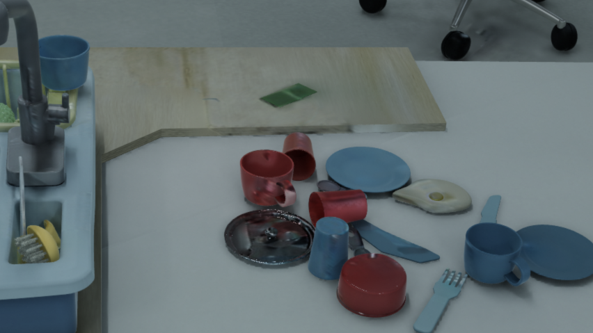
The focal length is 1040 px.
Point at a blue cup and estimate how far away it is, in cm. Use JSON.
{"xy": [495, 248], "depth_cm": 110.1}
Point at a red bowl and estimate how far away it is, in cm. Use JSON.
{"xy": [367, 289], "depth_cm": 99.5}
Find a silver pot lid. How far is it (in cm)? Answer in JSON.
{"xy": [296, 233], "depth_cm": 110.3}
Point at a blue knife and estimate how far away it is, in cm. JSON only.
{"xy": [416, 254], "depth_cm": 109.7}
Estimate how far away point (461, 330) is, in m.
1.008
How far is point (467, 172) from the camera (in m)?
1.248
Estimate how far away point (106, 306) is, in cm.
97.7
